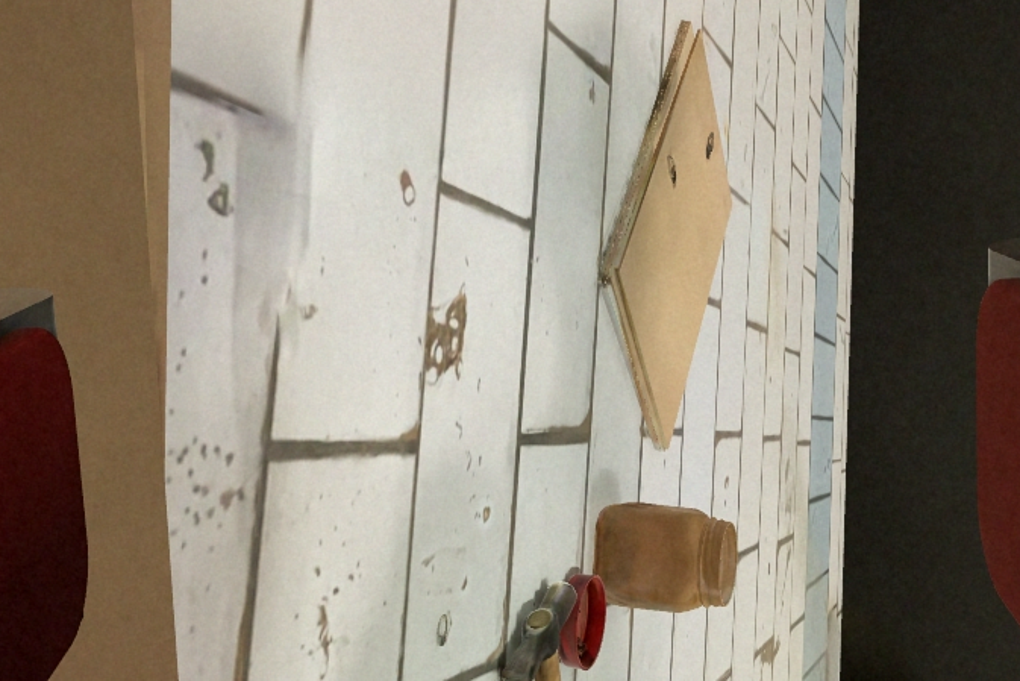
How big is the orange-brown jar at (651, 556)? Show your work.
Real size ≈ 11.2 cm
Edges: (594, 550), (736, 566)
Size in pixels = √((736 - 594)² + (566 - 550)²) = 143 px
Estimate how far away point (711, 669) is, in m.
1.188
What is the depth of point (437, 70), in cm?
59.8
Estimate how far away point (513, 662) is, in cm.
68.2
